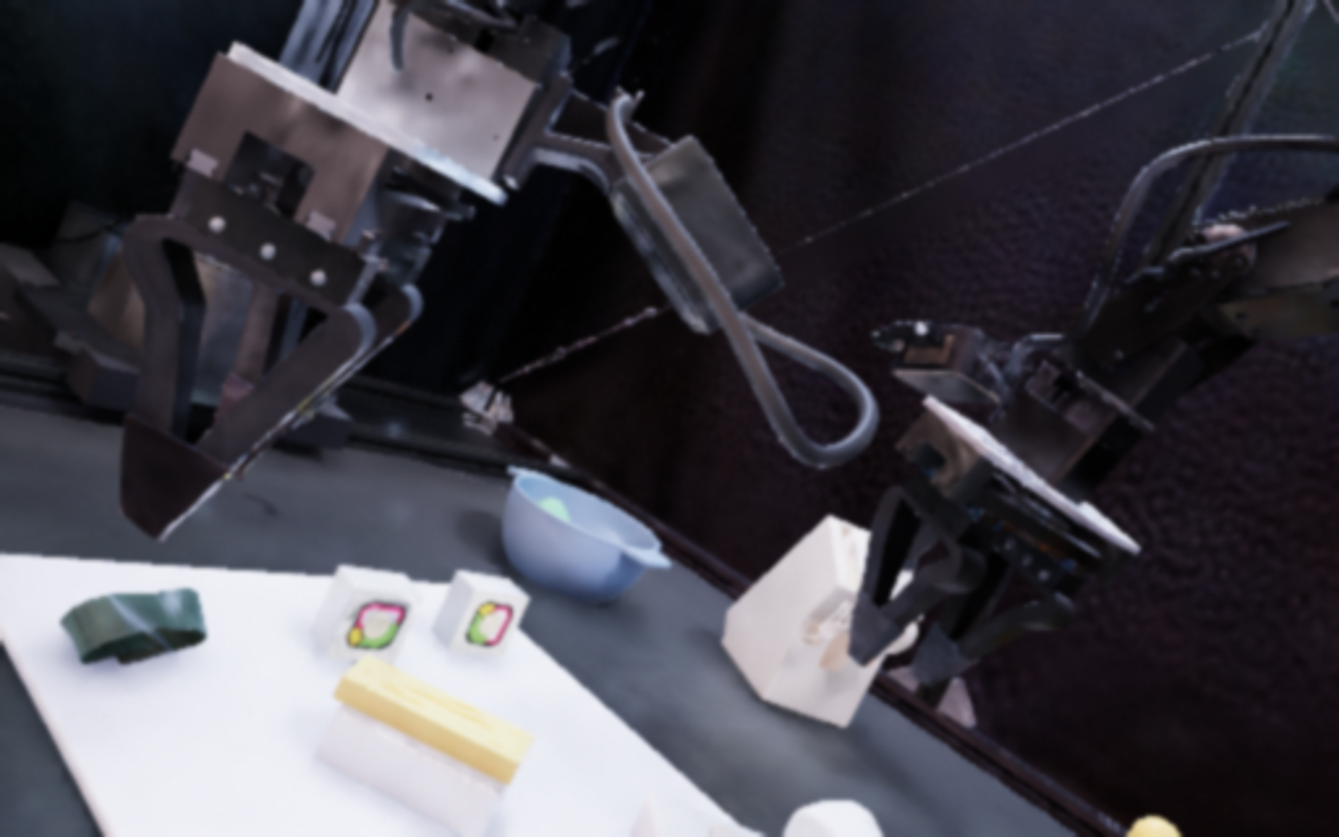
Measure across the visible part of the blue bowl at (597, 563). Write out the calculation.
Real size ≈ 10.9 cm
Edges: (504, 509), (640, 577)
Size in pixels = √((640 − 504)² + (577 − 509)²) = 152 px
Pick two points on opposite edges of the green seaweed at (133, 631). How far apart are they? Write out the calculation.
Real size ≈ 2.6 cm
Edges: (130, 593), (136, 661)
Size in pixels = √((136 − 130)² + (661 − 593)²) = 68 px
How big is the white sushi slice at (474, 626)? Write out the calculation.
Real size ≈ 4.2 cm
Edges: (462, 653), (496, 578)
Size in pixels = √((496 − 462)² + (653 − 578)²) = 82 px
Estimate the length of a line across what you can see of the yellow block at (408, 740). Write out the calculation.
Real size ≈ 7.0 cm
Edges: (339, 706), (506, 790)
Size in pixels = √((506 − 339)² + (790 − 706)²) = 187 px
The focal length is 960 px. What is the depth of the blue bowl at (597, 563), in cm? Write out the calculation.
Distance = focal length × real size ÷ size in pixels = 960 × 10.9 ÷ 152 = 68.8 cm
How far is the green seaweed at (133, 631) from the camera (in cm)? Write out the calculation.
Distance = focal length × real size ÷ size in pixels = 960 × 2.6 ÷ 68 = 36.7 cm
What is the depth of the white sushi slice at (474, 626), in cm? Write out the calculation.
Distance = focal length × real size ÷ size in pixels = 960 × 4.2 ÷ 82 = 49.2 cm
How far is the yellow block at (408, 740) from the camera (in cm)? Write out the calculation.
Distance = focal length × real size ÷ size in pixels = 960 × 7.0 ÷ 187 = 35.9 cm
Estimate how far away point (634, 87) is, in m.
1.057
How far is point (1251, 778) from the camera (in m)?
0.670
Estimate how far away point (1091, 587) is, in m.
0.747
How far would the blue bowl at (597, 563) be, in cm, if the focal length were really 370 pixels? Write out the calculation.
Distance = focal length × real size ÷ size in pixels = 370 × 10.9 ÷ 152 = 26.5 cm
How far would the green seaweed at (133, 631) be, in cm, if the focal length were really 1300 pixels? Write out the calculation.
Distance = focal length × real size ÷ size in pixels = 1300 × 2.6 ÷ 68 = 49.7 cm
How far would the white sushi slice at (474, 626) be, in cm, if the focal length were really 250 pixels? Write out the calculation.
Distance = focal length × real size ÷ size in pixels = 250 × 4.2 ÷ 82 = 12.8 cm
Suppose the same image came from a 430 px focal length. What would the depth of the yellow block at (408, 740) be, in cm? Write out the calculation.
Distance = focal length × real size ÷ size in pixels = 430 × 7.0 ÷ 187 = 16.1 cm
